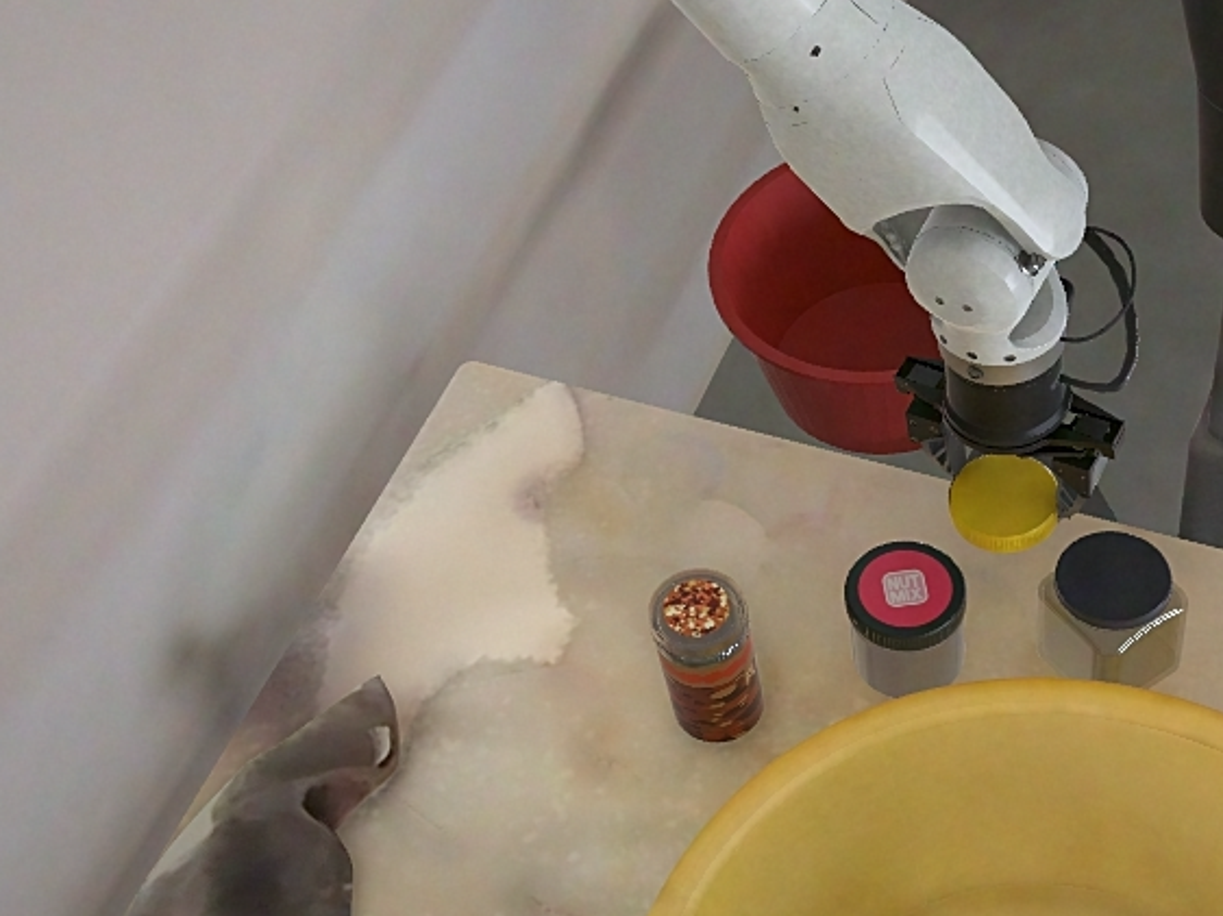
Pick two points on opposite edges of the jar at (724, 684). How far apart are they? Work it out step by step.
Actual size ≈ 6.2 cm
Endpoints: (670, 696), (759, 677)
Apparent size = √((759 − 670)² + (696 − 677)²) = 91 px
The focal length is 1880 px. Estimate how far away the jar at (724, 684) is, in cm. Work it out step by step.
Distance = focal length × actual size ÷ apparent size = 1880 × 6.2 ÷ 91 = 128.1 cm
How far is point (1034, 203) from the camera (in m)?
1.028
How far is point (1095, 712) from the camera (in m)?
1.121
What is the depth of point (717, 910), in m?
1.114
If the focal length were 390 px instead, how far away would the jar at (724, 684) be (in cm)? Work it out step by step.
Distance = focal length × actual size ÷ apparent size = 390 × 6.2 ÷ 91 = 26.6 cm
